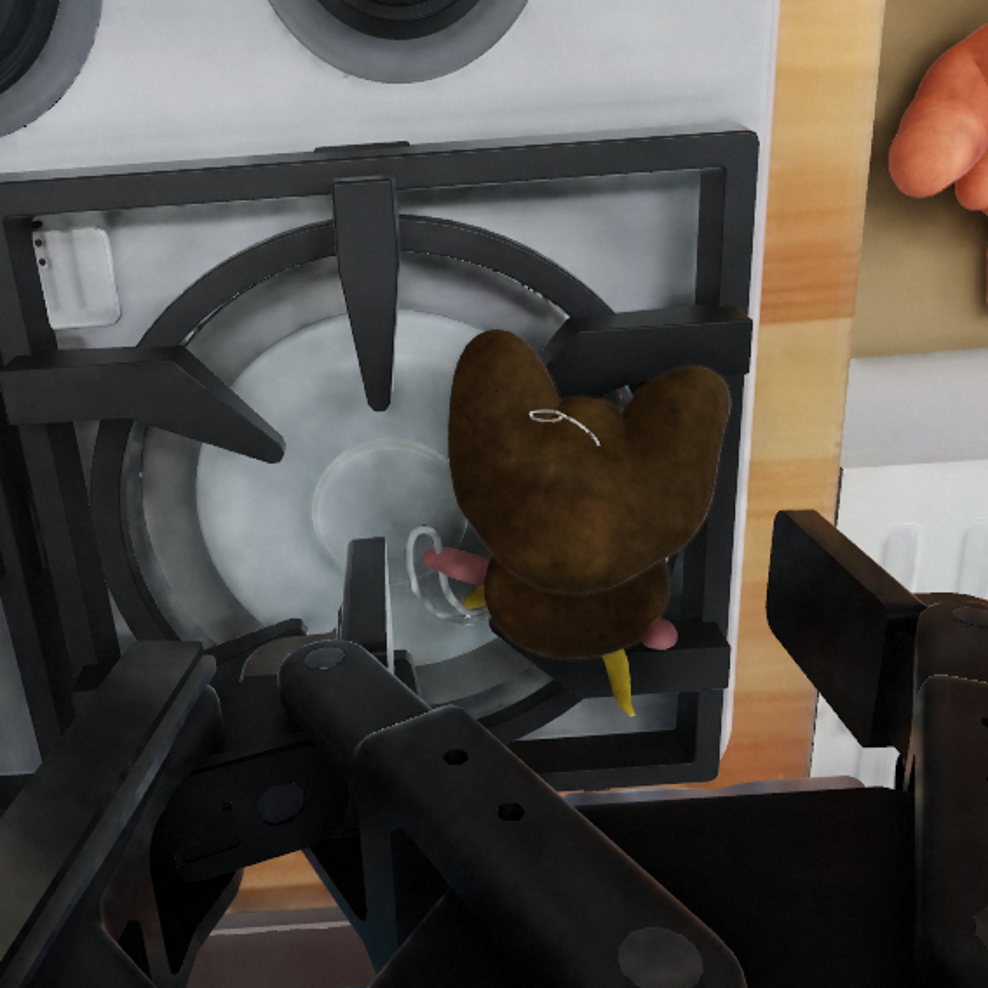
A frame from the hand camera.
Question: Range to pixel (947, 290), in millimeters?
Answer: 296 millimeters

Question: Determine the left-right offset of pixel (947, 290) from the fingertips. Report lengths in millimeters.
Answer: right: 141 millimeters

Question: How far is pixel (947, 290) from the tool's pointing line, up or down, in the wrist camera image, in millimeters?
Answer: up: 23 millimeters

